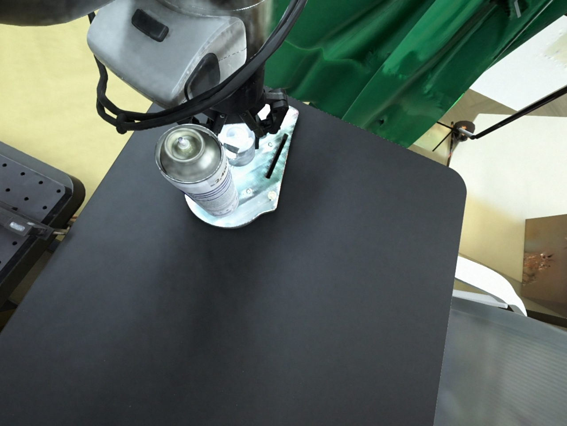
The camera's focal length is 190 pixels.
Query: Tell me how far into the scene the surface at 421,283 sits, measured from the camera.
A) 37.9 centimeters B) 77.1 centimeters C) 18.6 centimeters
Result: A
Query: How far away from the viewer does the surface at 25,175 sit?
A) 58.3 centimeters B) 15.7 centimeters C) 30.2 centimeters D) 8.1 centimeters
Result: C
Query: Say how far the surface at 324,130 is from the surface at 264,122.
A) 18.1 centimeters B) 11.9 centimeters
Result: A
Query: Identify the one closer to the camera: the surface at 264,122 or the surface at 207,140.
A) the surface at 207,140 B) the surface at 264,122
Result: A
Query: Work out how far the surface at 63,343 is from the surface at 24,411.
A) 2.4 centimeters B) 8.6 centimeters C) 4.5 centimeters D) 1.3 centimeters
Result: B
